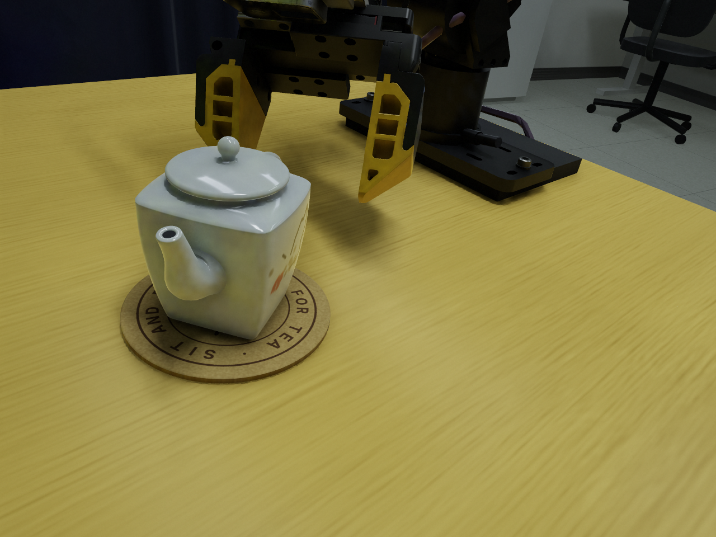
the teapot lid depth estimate: 23.2 centimeters.
length (the teapot lid): 5.0 centimeters.
